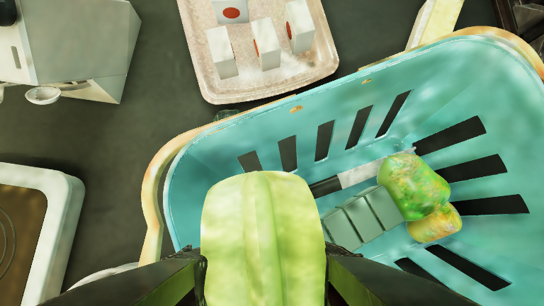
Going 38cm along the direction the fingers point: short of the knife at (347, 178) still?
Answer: no
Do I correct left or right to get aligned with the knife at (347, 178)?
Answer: right
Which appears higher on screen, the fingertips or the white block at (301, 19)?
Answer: the white block at (301, 19)
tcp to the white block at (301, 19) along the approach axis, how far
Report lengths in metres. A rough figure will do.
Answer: 0.19m
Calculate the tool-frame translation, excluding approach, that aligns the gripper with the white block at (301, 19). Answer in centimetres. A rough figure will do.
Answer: 3cm right / 12cm up
